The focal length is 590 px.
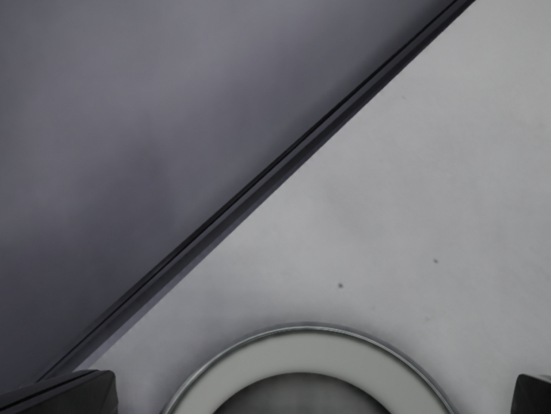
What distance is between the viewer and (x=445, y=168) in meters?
0.17

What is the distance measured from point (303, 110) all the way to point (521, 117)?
69 mm

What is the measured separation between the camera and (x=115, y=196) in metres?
0.15

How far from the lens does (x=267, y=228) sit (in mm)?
162

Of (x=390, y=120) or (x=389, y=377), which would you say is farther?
(x=390, y=120)

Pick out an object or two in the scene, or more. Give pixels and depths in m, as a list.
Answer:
- silver round cutter ring (298, 345): 0.122 m

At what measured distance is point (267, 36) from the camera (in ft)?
0.51

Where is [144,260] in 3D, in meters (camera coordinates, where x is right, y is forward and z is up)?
(-0.040, 0.183, -0.017)

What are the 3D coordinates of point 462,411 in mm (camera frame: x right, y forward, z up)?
(44, 140, -48)

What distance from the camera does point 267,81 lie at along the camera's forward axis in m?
0.17

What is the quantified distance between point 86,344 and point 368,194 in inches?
3.97

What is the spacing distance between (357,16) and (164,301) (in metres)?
0.11

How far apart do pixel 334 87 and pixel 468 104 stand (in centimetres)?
4.9

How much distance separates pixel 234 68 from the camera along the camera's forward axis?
0.15m

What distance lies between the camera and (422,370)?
0.11 meters

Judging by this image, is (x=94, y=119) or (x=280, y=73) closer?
(x=94, y=119)

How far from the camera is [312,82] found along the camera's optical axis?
0.19 m

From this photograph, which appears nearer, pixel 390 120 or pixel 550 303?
pixel 550 303
